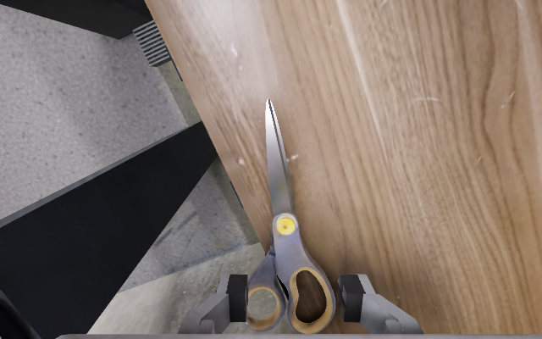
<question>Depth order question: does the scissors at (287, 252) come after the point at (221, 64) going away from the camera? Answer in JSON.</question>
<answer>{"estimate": true}</answer>
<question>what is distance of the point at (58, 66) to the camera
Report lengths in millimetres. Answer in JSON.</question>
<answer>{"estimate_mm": 1007}</answer>
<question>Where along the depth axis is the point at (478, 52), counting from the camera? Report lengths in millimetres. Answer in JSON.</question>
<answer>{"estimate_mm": 190}</answer>
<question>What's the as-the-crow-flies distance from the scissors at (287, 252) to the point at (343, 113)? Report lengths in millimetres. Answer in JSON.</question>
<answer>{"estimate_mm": 113}</answer>
